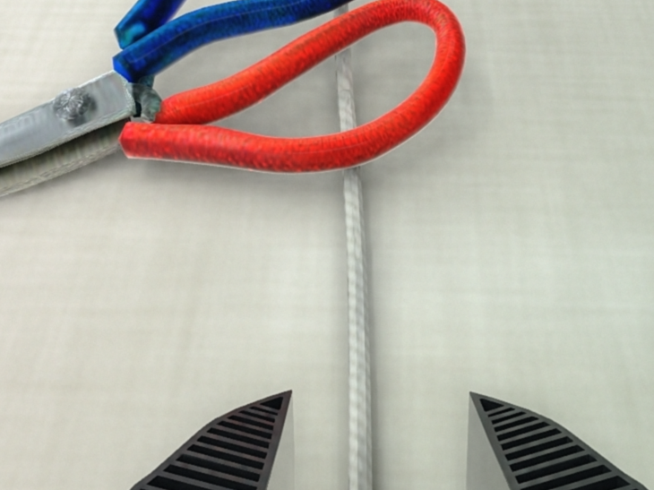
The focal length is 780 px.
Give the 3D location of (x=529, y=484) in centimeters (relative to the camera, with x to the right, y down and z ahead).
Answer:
(3.4, 4.0, 13.1)

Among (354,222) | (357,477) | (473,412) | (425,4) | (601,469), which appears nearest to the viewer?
(601,469)

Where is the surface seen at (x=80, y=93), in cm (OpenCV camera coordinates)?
(-7.8, -4.8, 24.8)

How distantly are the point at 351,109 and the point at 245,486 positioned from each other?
15.5cm

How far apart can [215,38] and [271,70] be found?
0.027m

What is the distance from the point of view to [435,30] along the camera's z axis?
0.252 m

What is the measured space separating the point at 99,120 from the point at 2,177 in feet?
0.118

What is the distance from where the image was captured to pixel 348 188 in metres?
0.240

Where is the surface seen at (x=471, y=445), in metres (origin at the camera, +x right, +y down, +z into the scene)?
(0.029, 0.041, 0.160)

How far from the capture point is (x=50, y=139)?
9.54 inches

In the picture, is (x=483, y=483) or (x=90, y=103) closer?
(x=483, y=483)

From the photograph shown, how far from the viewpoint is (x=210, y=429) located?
0.149 m

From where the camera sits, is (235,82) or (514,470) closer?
(514,470)

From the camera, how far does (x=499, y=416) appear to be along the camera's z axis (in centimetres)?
15.2

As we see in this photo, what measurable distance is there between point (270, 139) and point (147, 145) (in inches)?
1.49

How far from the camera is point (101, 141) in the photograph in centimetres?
25.0

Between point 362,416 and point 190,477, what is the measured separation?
0.067 metres

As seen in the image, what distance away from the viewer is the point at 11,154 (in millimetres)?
241

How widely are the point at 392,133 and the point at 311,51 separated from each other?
40 millimetres

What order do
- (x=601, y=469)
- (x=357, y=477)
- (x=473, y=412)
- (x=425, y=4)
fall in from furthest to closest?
(x=425, y=4), (x=357, y=477), (x=473, y=412), (x=601, y=469)

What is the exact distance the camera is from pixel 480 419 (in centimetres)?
15.1

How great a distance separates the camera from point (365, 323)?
21.2 centimetres

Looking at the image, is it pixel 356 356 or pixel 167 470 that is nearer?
pixel 167 470
